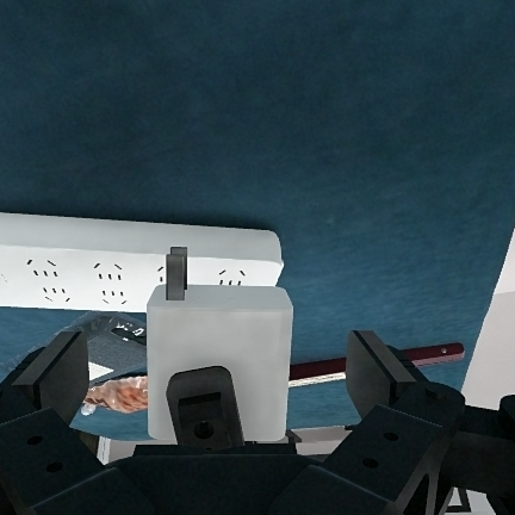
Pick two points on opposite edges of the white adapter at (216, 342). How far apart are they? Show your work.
Real size ≈ 4.9 cm
Edge pixels: (146, 342), (290, 344)
Size in pixels = √((290 − 146)² + (344 − 342)²) = 144 px
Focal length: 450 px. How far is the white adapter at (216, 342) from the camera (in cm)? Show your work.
Distance = focal length × real size ÷ size in pixels = 450 × 4.9 ÷ 144 = 15.3 cm
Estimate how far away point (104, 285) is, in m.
0.325
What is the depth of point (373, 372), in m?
0.122
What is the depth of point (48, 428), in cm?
8.0
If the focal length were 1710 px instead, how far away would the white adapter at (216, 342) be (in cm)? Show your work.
Distance = focal length × real size ÷ size in pixels = 1710 × 4.9 ÷ 144 = 58.2 cm
